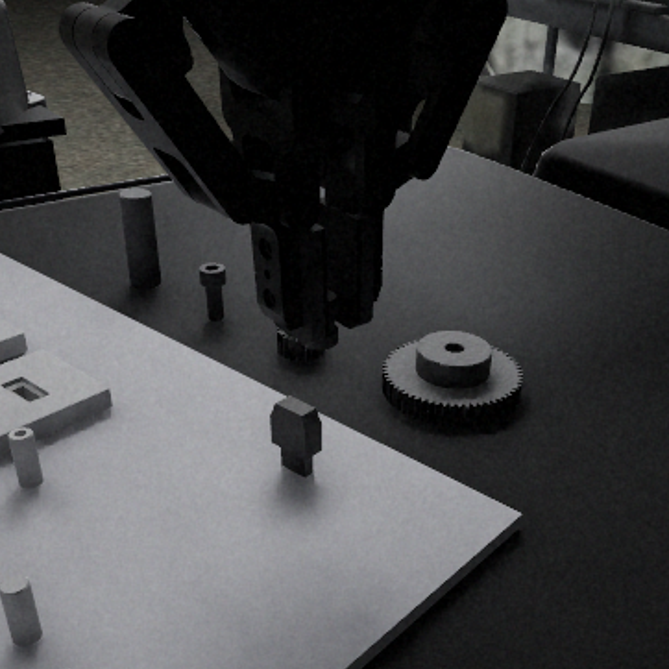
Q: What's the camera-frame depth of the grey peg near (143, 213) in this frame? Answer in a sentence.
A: The image puts the grey peg near (143, 213) at a depth of 0.465 m.
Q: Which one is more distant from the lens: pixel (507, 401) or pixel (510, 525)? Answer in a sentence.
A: Between pixel (507, 401) and pixel (510, 525), the one lying at greater depth is pixel (507, 401).
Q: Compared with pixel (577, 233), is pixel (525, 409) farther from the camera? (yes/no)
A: no
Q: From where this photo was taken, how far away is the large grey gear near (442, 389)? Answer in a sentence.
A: Looking through the camera, the large grey gear near (442, 389) is about 0.372 m away.
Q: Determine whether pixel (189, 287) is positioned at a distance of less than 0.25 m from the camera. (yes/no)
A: no
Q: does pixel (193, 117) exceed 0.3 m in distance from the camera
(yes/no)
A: no
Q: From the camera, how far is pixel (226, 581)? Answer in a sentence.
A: The distance from the camera to pixel (226, 581) comes out to 0.276 m.
